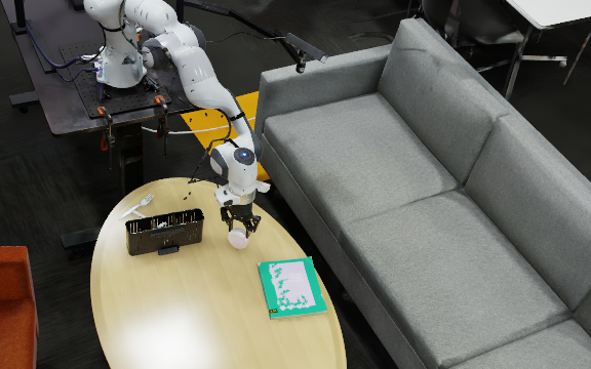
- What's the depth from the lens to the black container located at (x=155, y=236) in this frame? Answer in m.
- I'd estimate 2.67 m.
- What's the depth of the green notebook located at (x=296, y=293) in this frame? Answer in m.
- I'd estimate 2.68 m.
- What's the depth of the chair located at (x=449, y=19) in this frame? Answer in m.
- I'd estimate 4.01 m.
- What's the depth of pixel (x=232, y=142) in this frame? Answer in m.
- I'd estimate 2.59 m.
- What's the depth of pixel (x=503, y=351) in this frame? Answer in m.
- I'd estimate 2.78 m.
